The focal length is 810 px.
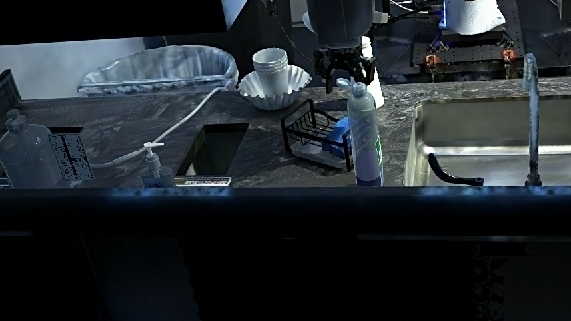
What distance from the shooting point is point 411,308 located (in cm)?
167.9

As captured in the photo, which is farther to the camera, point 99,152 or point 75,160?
point 99,152

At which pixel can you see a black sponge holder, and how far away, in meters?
[287, 145], 1.890 meters

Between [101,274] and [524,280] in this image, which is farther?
[101,274]

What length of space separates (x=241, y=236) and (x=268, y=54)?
23.82 inches

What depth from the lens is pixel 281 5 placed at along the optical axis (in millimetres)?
3294

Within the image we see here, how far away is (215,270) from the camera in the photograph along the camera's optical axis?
1736mm

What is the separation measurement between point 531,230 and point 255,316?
24.92 inches

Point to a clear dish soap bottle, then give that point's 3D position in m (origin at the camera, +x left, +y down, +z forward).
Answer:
(369,164), at (-0.168, 0.007, 1.603)

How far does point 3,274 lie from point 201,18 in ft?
2.930

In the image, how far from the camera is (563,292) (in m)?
1.587

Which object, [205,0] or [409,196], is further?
[409,196]

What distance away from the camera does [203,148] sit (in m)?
2.205

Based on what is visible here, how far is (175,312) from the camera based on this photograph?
1849 millimetres

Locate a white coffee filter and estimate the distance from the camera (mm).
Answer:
(255, 89), 2156 mm

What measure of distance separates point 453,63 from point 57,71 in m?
1.259

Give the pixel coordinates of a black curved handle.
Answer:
(462,181)

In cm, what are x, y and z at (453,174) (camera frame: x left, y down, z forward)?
(-41.3, 3.5, 198.0)

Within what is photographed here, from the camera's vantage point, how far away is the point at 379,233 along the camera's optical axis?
5.215 feet

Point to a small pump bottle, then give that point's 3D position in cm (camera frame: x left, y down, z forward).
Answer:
(149, 180), at (29.0, 4.2, 171.8)

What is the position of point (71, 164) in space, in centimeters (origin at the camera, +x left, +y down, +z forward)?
(44.1, 0.9, 165.5)

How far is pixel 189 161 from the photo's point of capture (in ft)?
6.518
